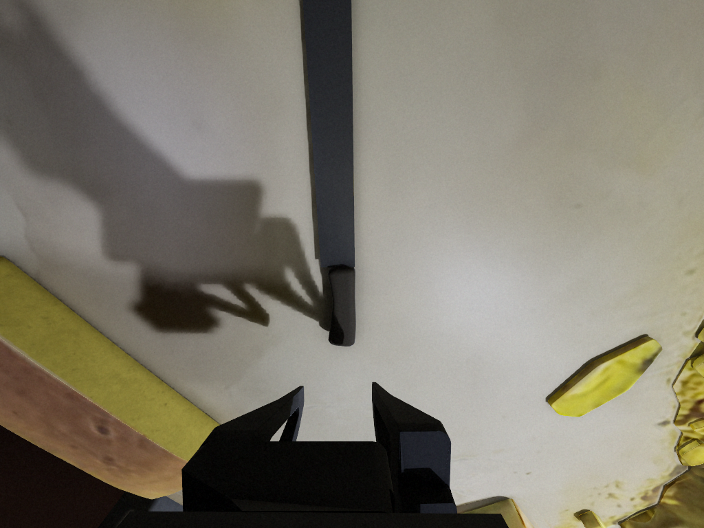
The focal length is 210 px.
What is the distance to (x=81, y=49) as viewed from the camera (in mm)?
131

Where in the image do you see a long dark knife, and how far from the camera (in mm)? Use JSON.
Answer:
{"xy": [330, 192], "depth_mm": 151}

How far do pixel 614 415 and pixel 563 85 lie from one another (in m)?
0.330

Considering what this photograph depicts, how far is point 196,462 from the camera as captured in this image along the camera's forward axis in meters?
0.074

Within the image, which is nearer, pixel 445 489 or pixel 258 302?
pixel 445 489

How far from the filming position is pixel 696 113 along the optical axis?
0.451ft

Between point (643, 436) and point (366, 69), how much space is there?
1.527ft

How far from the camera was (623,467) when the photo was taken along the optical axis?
26.3 cm

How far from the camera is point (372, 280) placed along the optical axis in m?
0.181

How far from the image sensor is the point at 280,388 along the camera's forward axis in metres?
0.226

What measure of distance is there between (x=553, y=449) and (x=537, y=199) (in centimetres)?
30.1

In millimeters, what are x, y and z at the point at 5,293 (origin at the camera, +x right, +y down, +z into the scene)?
(-273, 23, 169)

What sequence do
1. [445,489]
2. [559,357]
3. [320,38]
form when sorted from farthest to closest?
[559,357] → [320,38] → [445,489]

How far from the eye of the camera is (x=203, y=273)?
182 millimetres

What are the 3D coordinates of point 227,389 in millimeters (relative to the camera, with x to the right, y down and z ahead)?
(-132, 133, 228)

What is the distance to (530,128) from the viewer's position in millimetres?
142

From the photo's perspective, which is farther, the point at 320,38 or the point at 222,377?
the point at 222,377

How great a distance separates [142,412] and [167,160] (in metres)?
0.225

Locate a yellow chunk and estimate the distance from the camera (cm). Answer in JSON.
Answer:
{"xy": [602, 386], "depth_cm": 20.9}
